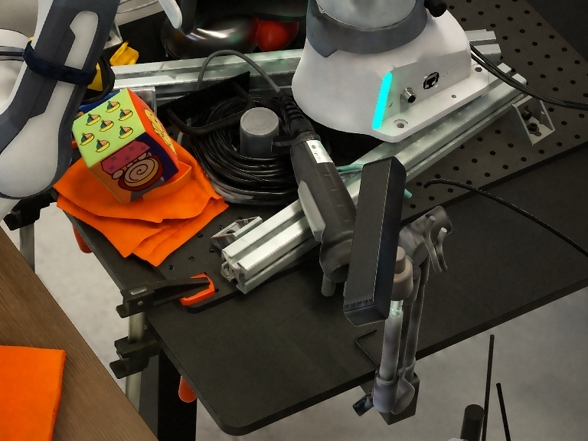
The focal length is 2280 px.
Operator: What distance separates the colorful toy cube @ column 114, row 158 from the camera? Tell me briefly.
Robot: The colorful toy cube @ column 114, row 158 sits 2.44 m from the camera.
Operator: What distance separates the black clamp @ column 195, row 291 from the camera? Tell me briefly.
Robot: The black clamp @ column 195, row 291 sits 2.41 m from the camera.
Operator: What distance separates the point at column 350, row 175 from the camera? Tell me briefly.
Robot: The point at column 350, row 175 sits 2.50 m from the camera.
Operator: What distance separates the point at column 163, row 371 from the camera? Tell me briefly.
Robot: The point at column 163, row 371 sits 2.67 m from the camera.
Operator: What distance separates the point at column 538, row 105 from the camera? Tell me briefly.
Robot: The point at column 538, row 105 sits 2.62 m from the camera.
